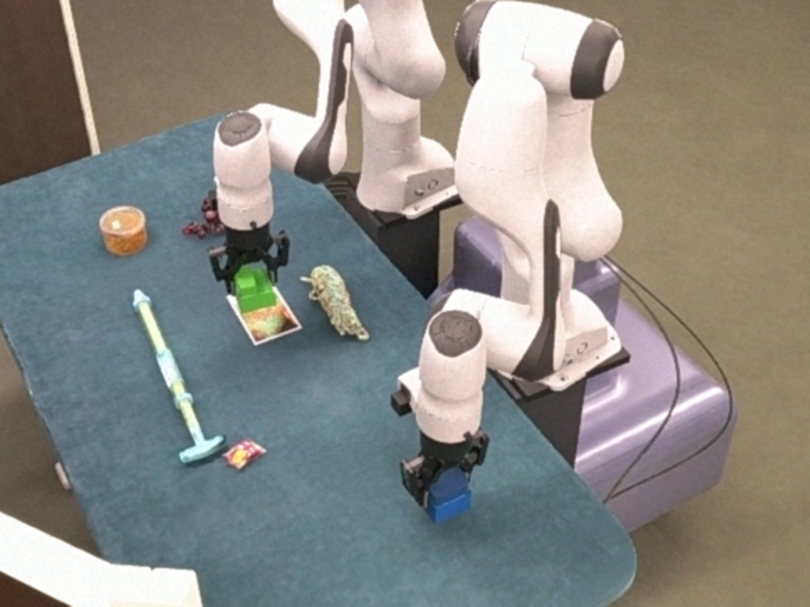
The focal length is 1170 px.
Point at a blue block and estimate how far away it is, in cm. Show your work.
Location: (458, 492)
Edges: (428, 503), (468, 483)
Apparent size = sqrt((468 - 428)**2 + (503 - 483)**2) = 45 px
True size ~ 6.5 cm
Depth = focal length * true size / apparent size = 1170 * 6.5 / 45 = 169.0 cm
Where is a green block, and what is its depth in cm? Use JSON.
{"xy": [257, 280], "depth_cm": 197.9}
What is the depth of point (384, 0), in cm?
201.3
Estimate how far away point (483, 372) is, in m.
1.530
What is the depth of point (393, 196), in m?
2.273
